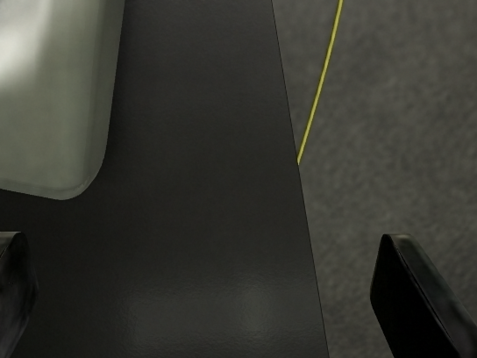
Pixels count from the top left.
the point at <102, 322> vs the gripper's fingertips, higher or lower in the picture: lower
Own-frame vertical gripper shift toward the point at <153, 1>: up
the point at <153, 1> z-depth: 274 millimetres
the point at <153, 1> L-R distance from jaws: 37 millimetres left
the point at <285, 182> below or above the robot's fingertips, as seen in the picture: above
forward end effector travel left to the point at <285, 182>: 185 millimetres
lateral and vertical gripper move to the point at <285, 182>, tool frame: 55 millimetres right / 86 millimetres down
